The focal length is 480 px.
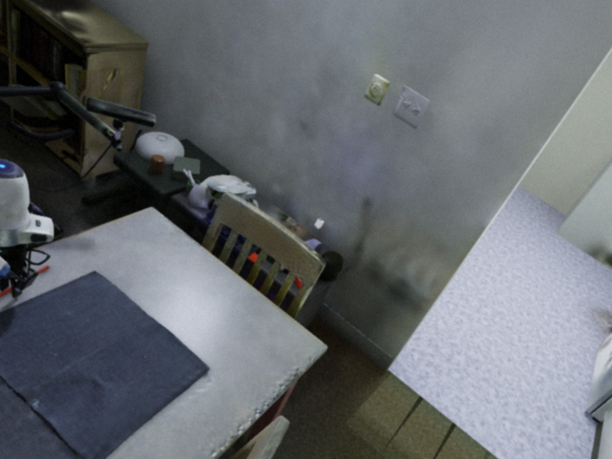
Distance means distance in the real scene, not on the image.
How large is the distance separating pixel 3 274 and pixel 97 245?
39.7 centimetres

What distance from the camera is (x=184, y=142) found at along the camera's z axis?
2617 mm

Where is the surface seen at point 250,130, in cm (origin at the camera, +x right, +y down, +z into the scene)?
(-25.7, -48.3, 240.8)

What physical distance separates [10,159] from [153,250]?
5.743ft

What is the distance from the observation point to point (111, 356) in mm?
1179

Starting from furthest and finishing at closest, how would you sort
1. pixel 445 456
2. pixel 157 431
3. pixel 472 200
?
1. pixel 445 456
2. pixel 472 200
3. pixel 157 431

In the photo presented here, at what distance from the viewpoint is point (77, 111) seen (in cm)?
155.1

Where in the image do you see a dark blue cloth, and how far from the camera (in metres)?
[78, 359], 1.147 metres

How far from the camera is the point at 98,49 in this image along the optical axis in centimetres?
241.8

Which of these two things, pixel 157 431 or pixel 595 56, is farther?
pixel 595 56

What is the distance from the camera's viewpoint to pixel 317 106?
213.3 cm

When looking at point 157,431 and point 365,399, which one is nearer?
point 157,431

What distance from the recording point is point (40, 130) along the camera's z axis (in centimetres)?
286.0

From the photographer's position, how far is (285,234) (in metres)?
1.536

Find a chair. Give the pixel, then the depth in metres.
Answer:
(241, 222), 1.600 metres

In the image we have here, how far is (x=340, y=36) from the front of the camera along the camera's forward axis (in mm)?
1957

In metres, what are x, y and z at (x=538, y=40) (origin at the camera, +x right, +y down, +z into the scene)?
(0.771, -0.623, 1.527)

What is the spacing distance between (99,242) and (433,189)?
122.6 centimetres

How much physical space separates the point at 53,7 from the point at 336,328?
6.951 ft
